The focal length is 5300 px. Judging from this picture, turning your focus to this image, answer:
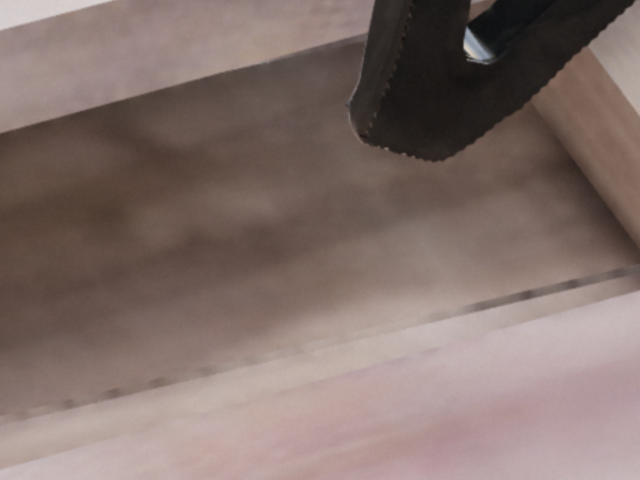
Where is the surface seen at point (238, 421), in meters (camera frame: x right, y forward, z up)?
(-0.009, 0.582, -0.020)

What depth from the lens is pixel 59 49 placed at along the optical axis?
64.4cm

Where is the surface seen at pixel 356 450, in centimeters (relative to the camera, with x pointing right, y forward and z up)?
(0.4, 58.0, -2.3)

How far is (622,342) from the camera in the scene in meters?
0.597

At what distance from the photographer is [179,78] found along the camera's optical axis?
657 mm

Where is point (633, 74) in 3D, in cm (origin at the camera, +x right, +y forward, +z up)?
(4.0, 66.8, 2.1)

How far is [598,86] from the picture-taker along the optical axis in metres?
0.672

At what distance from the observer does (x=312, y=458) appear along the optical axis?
0.578m

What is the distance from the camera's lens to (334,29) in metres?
0.665

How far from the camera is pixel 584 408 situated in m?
0.588

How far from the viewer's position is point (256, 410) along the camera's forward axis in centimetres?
58.4

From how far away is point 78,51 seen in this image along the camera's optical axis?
645 millimetres
